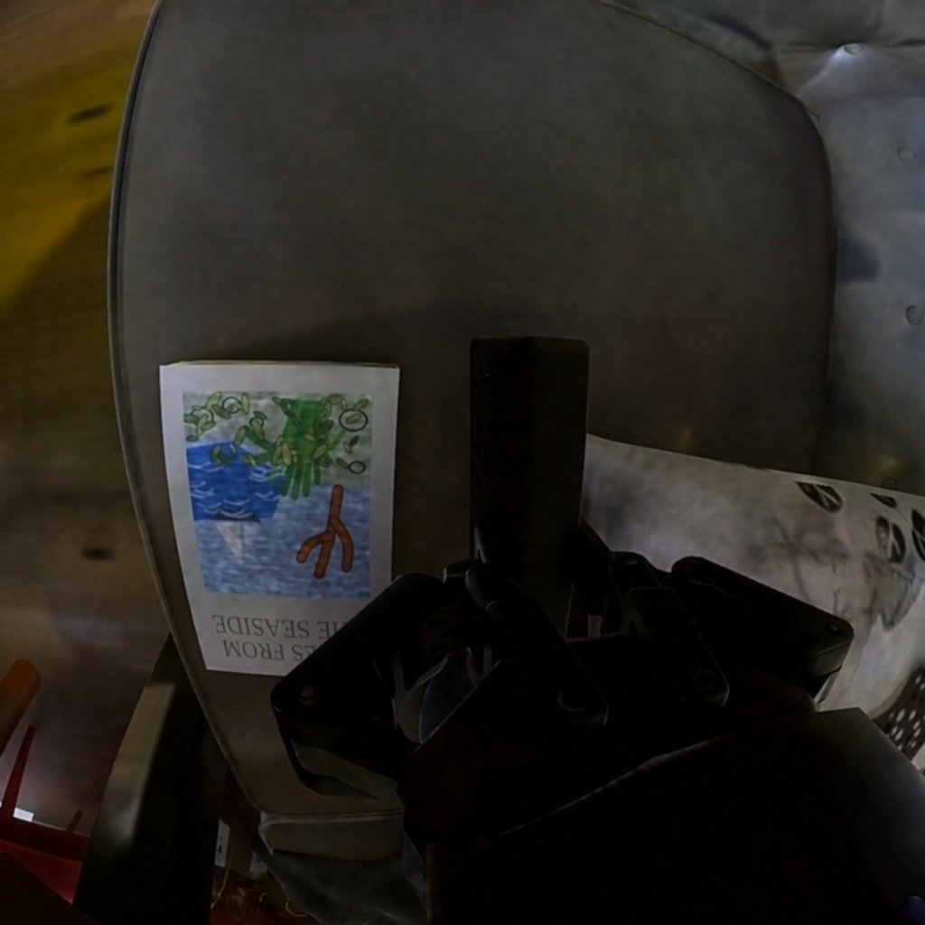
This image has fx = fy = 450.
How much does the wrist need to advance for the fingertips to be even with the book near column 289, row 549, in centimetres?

6.4 centimetres

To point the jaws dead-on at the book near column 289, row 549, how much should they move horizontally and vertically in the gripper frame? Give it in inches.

4.6 inches to the left, 1.3 inches down

